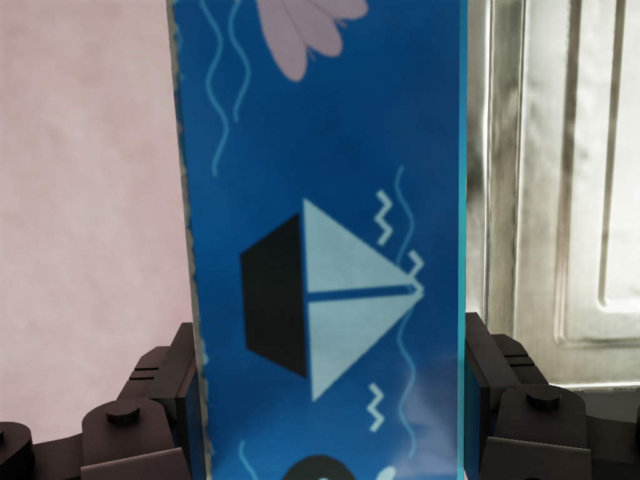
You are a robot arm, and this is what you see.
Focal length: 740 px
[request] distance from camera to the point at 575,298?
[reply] 8.6 inches
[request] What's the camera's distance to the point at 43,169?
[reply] 8.4 inches
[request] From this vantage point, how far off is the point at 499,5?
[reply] 7.4 inches
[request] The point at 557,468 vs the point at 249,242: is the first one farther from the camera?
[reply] Nope
